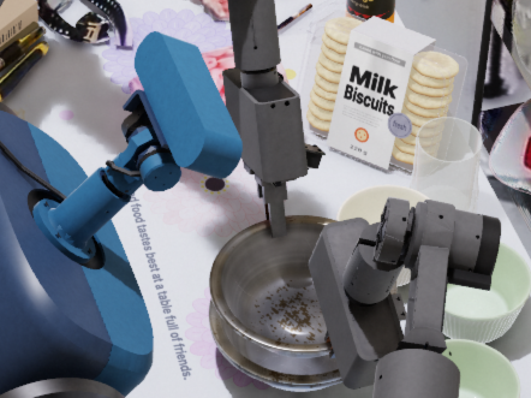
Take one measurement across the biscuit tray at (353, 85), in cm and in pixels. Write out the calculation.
Real size ≈ 15.6 cm
Edges: (349, 156), (400, 26)
Apparent size = sqrt((400 - 349)^2 + (156 - 26)^2) = 140 px
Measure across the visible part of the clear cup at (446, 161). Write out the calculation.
Real size ≈ 7.0 cm
Edges: (414, 157), (479, 167)
Apparent size = sqrt((479 - 414)^2 + (167 - 157)^2) = 66 px
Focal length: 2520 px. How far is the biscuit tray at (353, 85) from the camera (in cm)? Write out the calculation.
Depth = focal length * real size / apparent size = 2520 * 15.6 / 140 = 280.8 cm
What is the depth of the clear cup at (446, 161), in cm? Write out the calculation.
Depth = focal length * real size / apparent size = 2520 * 7.0 / 66 = 267.3 cm
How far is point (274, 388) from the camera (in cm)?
255.8
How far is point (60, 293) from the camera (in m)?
2.108
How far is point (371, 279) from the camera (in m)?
2.243
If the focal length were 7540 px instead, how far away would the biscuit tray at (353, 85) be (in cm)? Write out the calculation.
Depth = focal length * real size / apparent size = 7540 * 15.6 / 140 = 840.2 cm
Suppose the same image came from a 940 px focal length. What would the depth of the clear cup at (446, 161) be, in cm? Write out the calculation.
Depth = focal length * real size / apparent size = 940 * 7.0 / 66 = 99.7 cm
